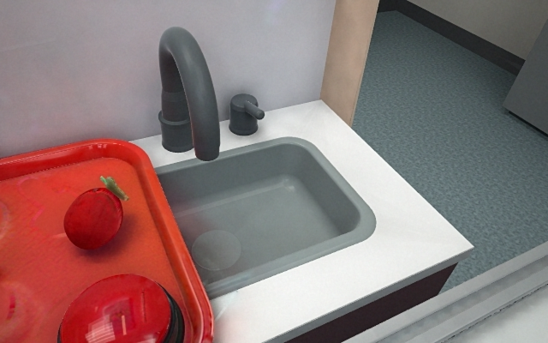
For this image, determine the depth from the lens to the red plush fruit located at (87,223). It's about 12.6 in away.
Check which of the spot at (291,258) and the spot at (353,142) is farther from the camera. The spot at (353,142), I'd say.
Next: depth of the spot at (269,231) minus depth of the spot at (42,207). About 3.2 in further away.
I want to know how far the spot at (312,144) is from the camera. I'd say 19.5 in.
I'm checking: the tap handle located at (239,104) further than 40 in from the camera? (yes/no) No.
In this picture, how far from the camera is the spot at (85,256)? 13.6 in or so.
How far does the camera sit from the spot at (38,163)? I'd estimate 16.5 in.
